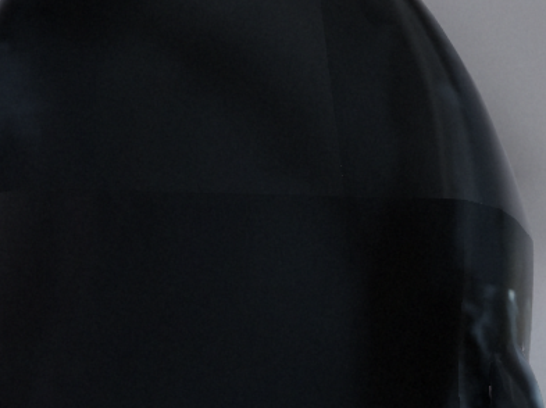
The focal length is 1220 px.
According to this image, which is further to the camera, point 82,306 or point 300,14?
point 300,14

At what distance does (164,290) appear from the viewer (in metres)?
0.136

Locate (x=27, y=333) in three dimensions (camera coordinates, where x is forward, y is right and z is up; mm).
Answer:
(134, -27, -14)

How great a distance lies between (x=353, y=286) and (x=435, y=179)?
17 millimetres

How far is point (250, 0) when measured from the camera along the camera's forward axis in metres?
0.155

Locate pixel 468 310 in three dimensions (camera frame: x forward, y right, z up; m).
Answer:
(0.145, 0.023, -0.012)

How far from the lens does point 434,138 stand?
0.149 m

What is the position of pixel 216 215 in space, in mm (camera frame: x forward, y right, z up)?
(139, -6, -1)

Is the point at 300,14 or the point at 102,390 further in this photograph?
the point at 300,14

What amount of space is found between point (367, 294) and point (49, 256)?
37 mm

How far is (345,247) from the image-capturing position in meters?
0.143

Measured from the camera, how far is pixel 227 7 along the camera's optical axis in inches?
6.03

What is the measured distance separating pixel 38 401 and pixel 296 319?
0.100ft

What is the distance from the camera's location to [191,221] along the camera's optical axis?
0.138 m

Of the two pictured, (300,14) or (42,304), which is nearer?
(42,304)

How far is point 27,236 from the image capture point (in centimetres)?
13.6

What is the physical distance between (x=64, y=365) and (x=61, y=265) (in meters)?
0.011

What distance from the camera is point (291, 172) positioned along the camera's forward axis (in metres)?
0.143

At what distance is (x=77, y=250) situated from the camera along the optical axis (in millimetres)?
135

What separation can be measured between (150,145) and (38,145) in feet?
0.042
